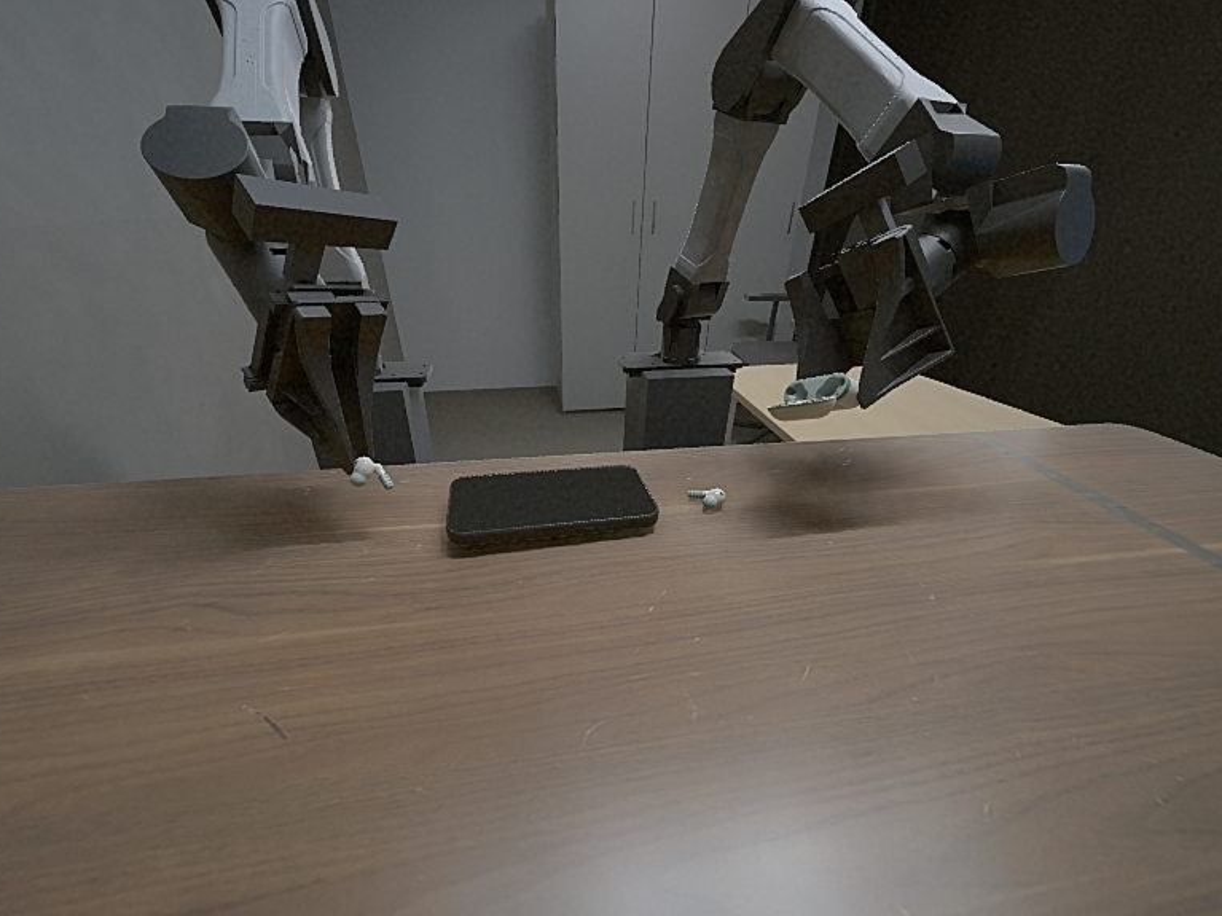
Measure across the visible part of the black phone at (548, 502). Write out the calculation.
Real size ≈ 16.9 cm
Edges: (447, 512), (649, 493)
Size in pixels = √((649 − 447)² + (512 − 493)²) = 203 px
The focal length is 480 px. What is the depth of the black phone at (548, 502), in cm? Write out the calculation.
Depth = focal length × real size / size in pixels = 480 × 16.9 / 203 = 40.0 cm
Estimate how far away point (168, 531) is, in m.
0.39
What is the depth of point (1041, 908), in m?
0.19
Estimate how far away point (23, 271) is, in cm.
73.9
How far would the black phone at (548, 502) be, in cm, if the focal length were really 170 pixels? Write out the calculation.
Depth = focal length × real size / size in pixels = 170 × 16.9 / 203 = 14.2 cm
